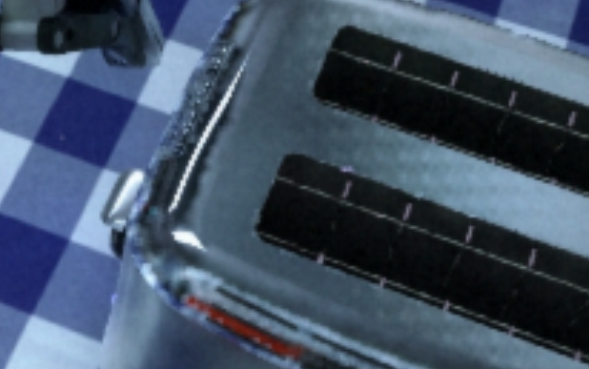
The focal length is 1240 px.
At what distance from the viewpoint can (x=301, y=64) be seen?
1.468 feet

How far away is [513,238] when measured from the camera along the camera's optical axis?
1.427ft

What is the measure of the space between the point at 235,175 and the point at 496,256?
0.319 feet

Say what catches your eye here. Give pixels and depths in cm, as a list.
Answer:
- silver toaster [427, 210]: 43.8 cm

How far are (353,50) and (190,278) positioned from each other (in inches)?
4.70

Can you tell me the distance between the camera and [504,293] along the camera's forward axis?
46.9cm

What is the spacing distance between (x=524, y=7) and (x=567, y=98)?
0.864 feet

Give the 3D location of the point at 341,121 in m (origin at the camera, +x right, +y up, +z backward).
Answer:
(0.016, 0.022, -0.438)

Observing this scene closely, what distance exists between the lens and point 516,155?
500 millimetres

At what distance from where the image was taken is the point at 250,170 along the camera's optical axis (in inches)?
16.73

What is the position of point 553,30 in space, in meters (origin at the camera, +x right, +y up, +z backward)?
(0.141, 0.085, -0.699)

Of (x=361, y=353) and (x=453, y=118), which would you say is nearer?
(x=361, y=353)

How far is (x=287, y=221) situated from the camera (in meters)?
0.482

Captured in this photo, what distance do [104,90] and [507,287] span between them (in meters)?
0.271

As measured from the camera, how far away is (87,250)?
1.992 feet

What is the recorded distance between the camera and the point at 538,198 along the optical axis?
16.98 inches
